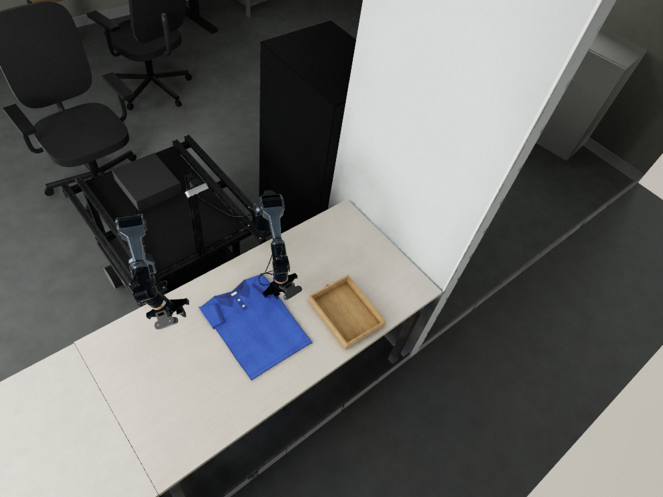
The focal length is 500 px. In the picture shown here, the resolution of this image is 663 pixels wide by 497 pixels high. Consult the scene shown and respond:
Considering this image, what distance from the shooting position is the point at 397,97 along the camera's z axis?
6.595 ft

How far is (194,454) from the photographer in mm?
1782

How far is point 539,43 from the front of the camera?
4.771 feet

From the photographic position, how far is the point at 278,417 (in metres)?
2.646

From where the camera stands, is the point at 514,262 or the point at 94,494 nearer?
the point at 94,494

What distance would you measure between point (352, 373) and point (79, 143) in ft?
6.924

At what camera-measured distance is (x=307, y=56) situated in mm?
2492

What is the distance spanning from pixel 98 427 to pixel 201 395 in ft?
1.207

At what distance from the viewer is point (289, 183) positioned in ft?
9.759

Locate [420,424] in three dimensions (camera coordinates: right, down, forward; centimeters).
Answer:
(47.8, 94.7, 271.0)

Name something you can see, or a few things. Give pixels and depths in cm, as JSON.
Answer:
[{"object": "blue cloth", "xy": [254, 326], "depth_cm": 210.9}, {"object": "box", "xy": [337, 306], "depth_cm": 221.7}]

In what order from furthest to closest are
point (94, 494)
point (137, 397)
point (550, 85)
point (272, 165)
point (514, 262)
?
point (514, 262)
point (272, 165)
point (137, 397)
point (94, 494)
point (550, 85)

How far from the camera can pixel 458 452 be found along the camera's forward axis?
2.644 meters

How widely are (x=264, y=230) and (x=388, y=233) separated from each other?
60.9 centimetres

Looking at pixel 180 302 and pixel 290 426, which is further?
pixel 290 426

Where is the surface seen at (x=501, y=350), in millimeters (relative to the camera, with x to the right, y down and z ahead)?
(1026, 616, 3048)

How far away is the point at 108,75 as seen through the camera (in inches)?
122.05

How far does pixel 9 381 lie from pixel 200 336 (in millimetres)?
694
